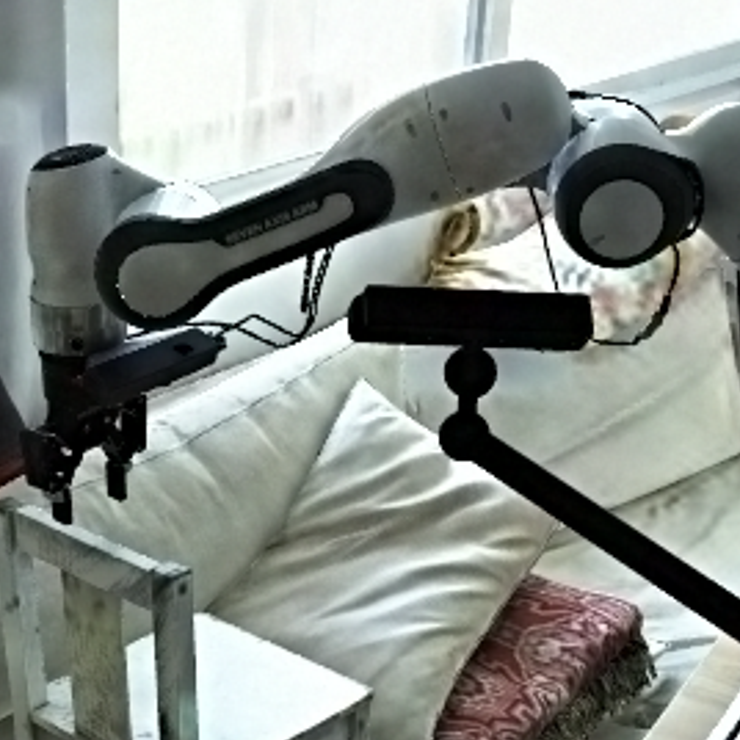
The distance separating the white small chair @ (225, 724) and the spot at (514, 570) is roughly 2.2ft.
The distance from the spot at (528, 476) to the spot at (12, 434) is 3.6ft.
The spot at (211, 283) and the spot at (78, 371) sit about 0.6ft from each other.
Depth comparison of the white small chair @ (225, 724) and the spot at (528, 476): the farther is the white small chair @ (225, 724).
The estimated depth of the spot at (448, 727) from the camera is 7.5ft.
